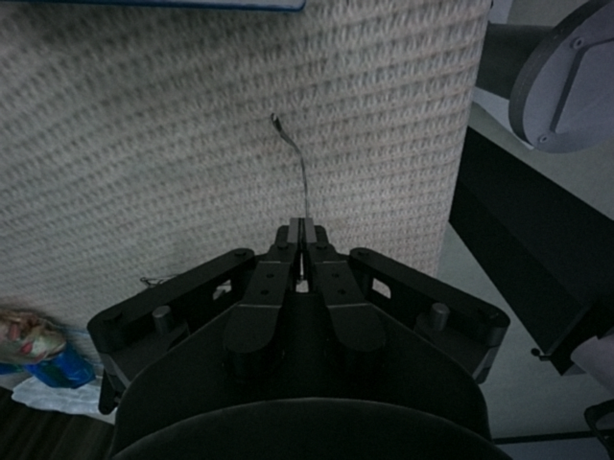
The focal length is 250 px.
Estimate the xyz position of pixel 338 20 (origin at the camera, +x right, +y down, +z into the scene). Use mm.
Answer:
(16, -109, 132)

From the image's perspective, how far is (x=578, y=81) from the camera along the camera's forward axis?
13.40 inches

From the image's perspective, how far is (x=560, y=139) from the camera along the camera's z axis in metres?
0.40

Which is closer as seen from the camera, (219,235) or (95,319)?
(95,319)

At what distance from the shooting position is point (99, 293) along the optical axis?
0.902 ft

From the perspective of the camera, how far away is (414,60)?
14.5 centimetres

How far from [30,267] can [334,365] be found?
0.33 meters

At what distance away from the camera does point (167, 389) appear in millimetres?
56

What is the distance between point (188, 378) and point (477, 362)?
0.07 m

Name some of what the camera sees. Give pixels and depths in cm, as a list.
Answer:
- gold snack packet (25,328): 28.1 cm
- blue packet (66,373): 34.6 cm

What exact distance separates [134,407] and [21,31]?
196 millimetres

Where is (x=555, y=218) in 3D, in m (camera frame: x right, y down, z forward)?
(0.417, -0.020, 0.428)

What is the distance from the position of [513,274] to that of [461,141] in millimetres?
386

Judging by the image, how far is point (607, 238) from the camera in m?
0.38

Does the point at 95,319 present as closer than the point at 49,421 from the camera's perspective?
Yes

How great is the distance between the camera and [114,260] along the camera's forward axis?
0.795 feet

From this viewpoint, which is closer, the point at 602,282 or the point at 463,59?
the point at 463,59

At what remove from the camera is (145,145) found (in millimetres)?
172
